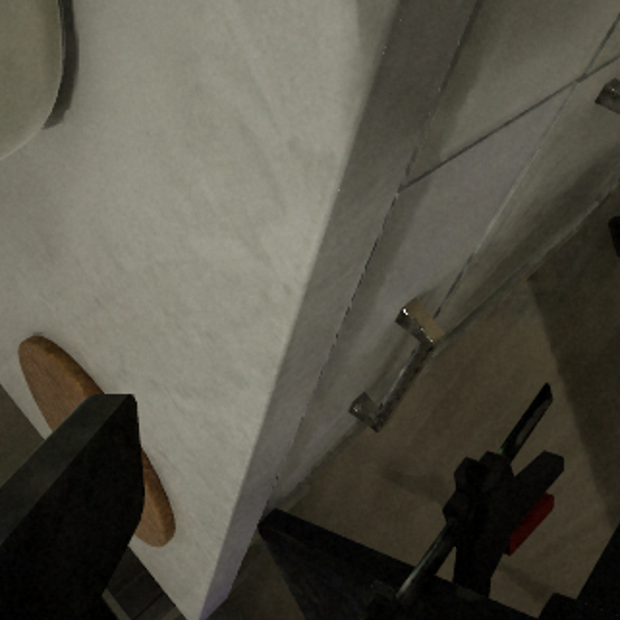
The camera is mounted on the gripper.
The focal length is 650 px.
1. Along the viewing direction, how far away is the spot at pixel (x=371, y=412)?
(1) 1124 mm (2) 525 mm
2
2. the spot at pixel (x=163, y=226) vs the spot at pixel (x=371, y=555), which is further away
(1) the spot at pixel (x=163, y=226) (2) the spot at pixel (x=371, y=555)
2
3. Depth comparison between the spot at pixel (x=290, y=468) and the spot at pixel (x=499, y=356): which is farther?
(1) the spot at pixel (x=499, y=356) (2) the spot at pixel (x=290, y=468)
1
